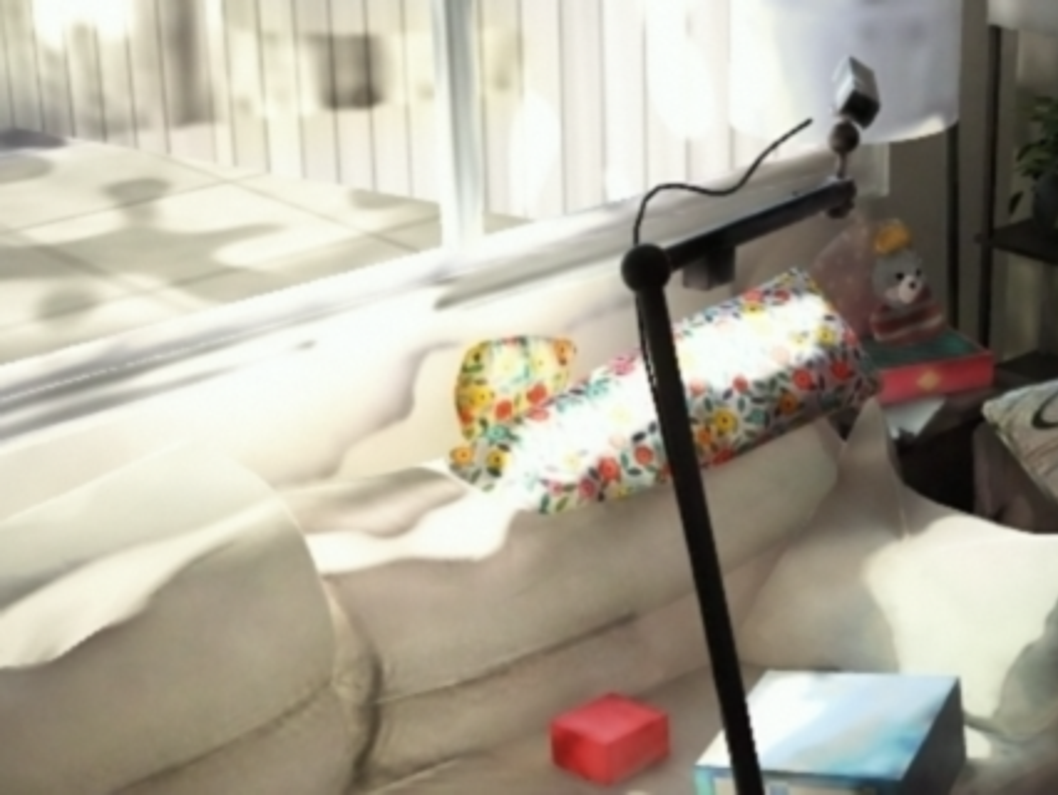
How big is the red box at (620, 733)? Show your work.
Physical span ≈ 15.5 cm
Edge pixels: (559, 765), (662, 713)
Apparent span = √((662 − 559)² + (765 − 713)²) = 115 px
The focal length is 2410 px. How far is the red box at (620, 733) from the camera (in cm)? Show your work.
Depth = focal length × physical span / apparent span = 2410 × 15.5 / 115 = 324.8 cm
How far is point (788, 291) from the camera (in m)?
3.712
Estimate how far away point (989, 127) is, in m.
4.275
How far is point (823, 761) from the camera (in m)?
2.971
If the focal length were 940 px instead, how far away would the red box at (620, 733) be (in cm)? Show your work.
Depth = focal length × physical span / apparent span = 940 × 15.5 / 115 = 126.7 cm
